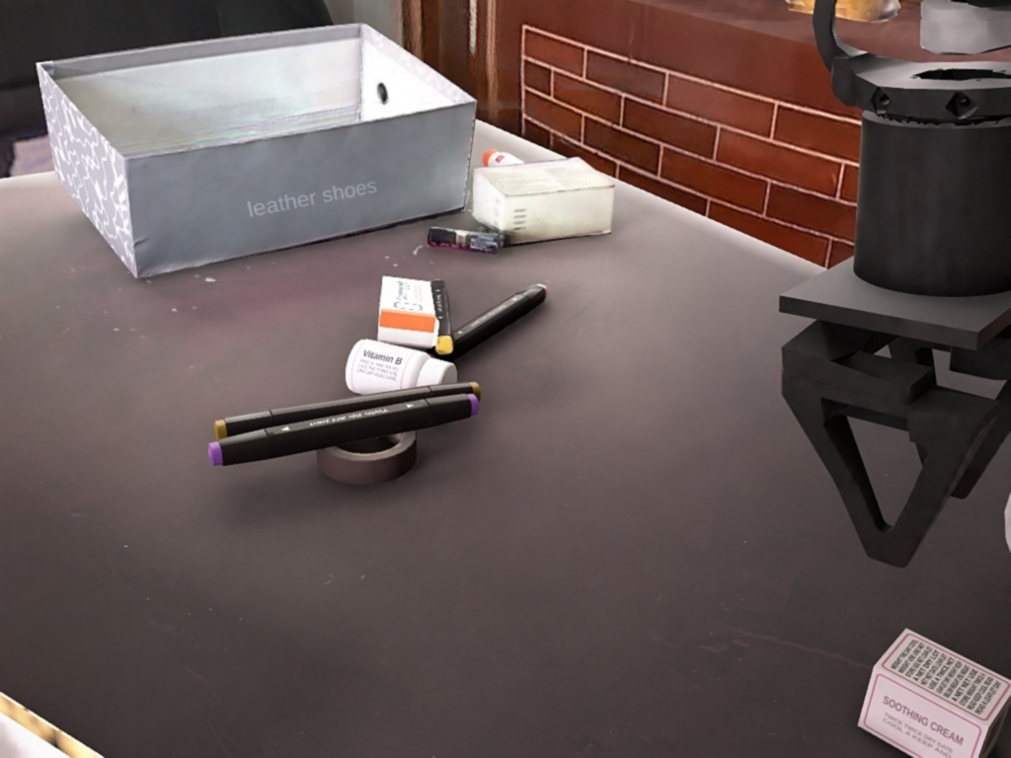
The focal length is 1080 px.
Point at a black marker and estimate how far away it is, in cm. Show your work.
Pixel: (334, 433)
Edges: (209, 455), (478, 402)
Size in pixels = √((478 − 209)² + (455 − 402)²) = 274 px
True size ≈ 15.1 cm
Depth = focal length × true size ÷ size in pixels = 1080 × 15.1 ÷ 274 = 59.5 cm
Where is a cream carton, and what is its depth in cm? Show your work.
Pixel: (532, 209)
Edges: (472, 209), (614, 194)
Size in pixels = √((614 − 472)² + (209 − 194)²) = 143 px
True size ≈ 12.5 cm
Depth = focal length × true size ÷ size in pixels = 1080 × 12.5 ÷ 143 = 94.4 cm
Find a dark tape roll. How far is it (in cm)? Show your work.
Pixel: (404, 459)
Edges: (322, 471), (416, 453)
Size in pixels = √((416 − 322)² + (471 − 453)²) = 96 px
True size ≈ 5.2 cm
Depth = focal length × true size ÷ size in pixels = 1080 × 5.2 ÷ 96 = 58.5 cm
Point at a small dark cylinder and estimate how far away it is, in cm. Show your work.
Pixel: (462, 241)
Edges: (427, 236), (498, 244)
Size in pixels = √((498 − 427)² + (244 − 236)²) = 71 px
True size ≈ 5.9 cm
Depth = focal length × true size ÷ size in pixels = 1080 × 5.9 ÷ 71 = 89.7 cm
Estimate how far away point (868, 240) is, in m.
0.358
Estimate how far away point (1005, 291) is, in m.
0.345
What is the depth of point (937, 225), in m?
0.337
